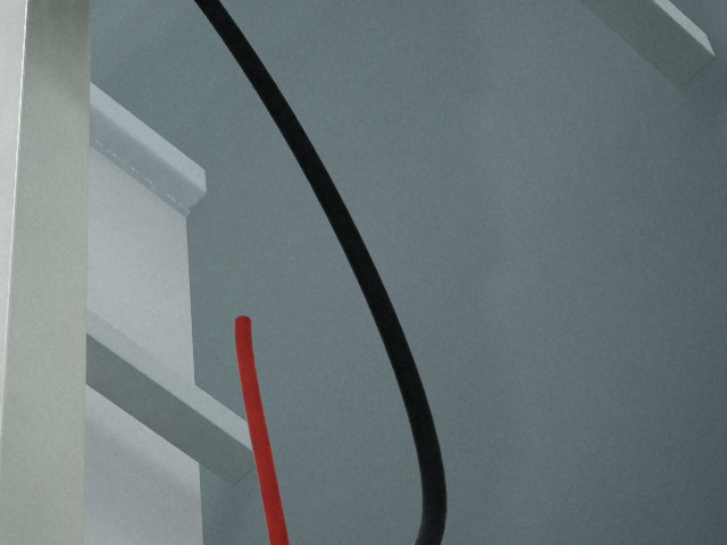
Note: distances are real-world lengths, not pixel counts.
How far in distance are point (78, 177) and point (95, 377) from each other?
1.407 meters

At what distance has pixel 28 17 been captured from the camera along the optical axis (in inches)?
28.83

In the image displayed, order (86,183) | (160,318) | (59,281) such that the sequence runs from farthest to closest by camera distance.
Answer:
(160,318)
(86,183)
(59,281)

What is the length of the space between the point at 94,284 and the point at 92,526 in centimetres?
35.8

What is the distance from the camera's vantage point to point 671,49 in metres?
1.957

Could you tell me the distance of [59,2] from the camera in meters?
0.757

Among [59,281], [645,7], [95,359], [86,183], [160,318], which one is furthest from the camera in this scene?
[160,318]

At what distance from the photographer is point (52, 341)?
1.999 ft

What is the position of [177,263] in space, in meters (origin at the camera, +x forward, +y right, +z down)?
(2.487, -0.185, -0.008)

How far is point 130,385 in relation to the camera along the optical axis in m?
2.086

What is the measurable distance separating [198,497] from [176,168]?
48.0 cm

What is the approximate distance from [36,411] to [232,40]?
156 mm

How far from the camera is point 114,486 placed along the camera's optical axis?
6.853ft

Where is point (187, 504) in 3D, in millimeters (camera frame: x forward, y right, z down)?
(2163, -152, 201)

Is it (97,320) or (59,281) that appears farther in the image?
(97,320)

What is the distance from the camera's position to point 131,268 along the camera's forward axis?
240.0cm

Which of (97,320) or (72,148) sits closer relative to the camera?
(72,148)

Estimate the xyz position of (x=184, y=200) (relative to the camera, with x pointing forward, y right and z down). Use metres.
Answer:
(2.573, -0.184, -0.074)

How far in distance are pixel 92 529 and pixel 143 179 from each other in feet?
2.018

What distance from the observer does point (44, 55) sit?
723 millimetres

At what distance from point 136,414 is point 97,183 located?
0.431 m

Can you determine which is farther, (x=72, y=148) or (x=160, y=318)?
(x=160, y=318)

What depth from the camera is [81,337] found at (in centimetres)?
62.2
